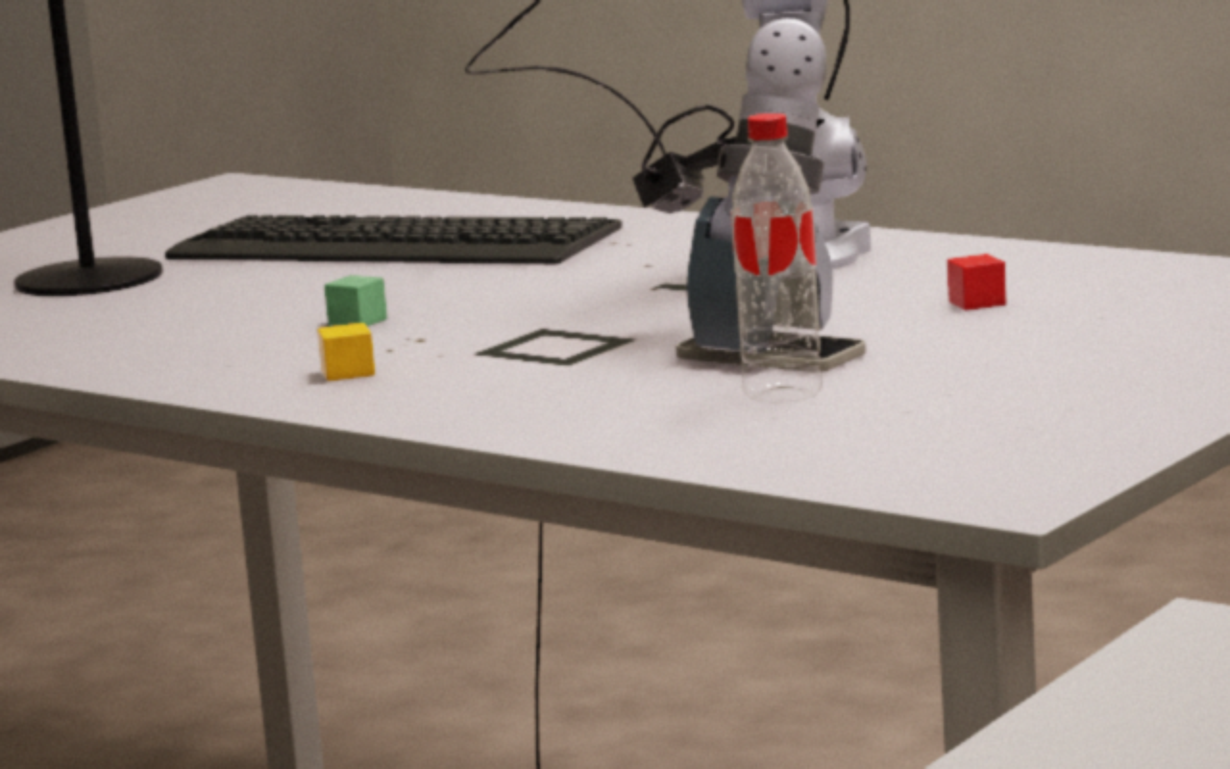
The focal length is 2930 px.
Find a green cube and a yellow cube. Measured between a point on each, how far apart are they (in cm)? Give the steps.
Green cube: at (350, 289), depth: about 266.5 cm
Yellow cube: at (356, 350), depth: about 248.8 cm
Gap across the image: about 6.2 cm
Depth gap = 266.5 - 248.8 = 17.7 cm
Straight-line distance = sqrt(gap across the image^2 + depth gap^2) = sqrt(6.2^2 + 17.7^2) = 18.8 cm
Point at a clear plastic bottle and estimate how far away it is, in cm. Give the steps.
Pixel: (788, 225)
Edge pixels: (767, 140), (784, 403)
Span in the image = sqrt((784 - 767)^2 + (403 - 140)^2) = 264 px
True span: about 20.7 cm
Distance from the camera = focal length * true span / span in the image = 2930 * 20.7 / 264 = 229.7 cm
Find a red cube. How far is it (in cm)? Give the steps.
Pixel: (986, 272)
Edge pixels: (947, 284), (1004, 280)
Span in the image = sqrt((1004 - 947)^2 + (284 - 280)^2) = 57 px
True span: about 5.1 cm
Distance from the camera = focal length * true span / span in the image = 2930 * 5.1 / 57 = 262.2 cm
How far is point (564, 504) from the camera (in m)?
2.262
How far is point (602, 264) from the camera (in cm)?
287.4
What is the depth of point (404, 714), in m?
3.832
